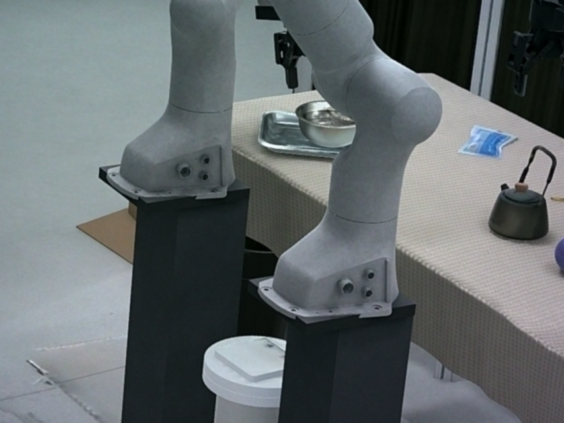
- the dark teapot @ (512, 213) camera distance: 407 centimetres
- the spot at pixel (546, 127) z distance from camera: 487 centimetres
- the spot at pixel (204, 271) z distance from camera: 418 centimetres
